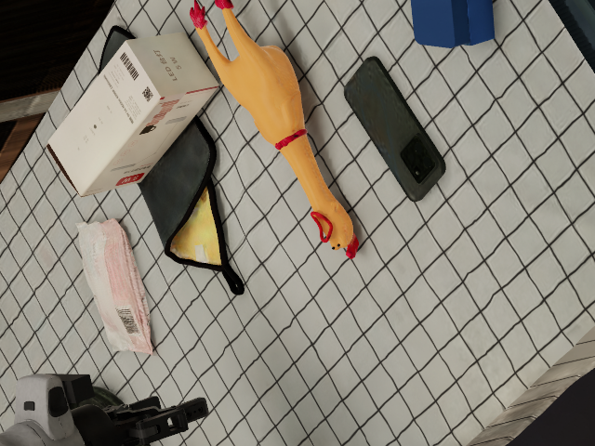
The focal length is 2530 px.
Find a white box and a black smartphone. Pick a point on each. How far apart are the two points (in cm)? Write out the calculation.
White box: pixel (138, 115), depth ≈ 291.0 cm
Black smartphone: pixel (392, 128), depth ≈ 271.5 cm
Offset in the image plane ≈ 28.2 cm
Depth offset = 291.0 − 271.5 = 19.5 cm
Distance = √(offset in the image plane² + depth offset²) = √(28.2² + 19.5²) = 34.3 cm
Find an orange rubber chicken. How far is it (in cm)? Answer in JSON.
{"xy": [263, 76], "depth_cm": 278.4}
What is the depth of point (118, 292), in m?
3.185
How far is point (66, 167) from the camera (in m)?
3.016
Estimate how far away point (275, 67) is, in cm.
278.9
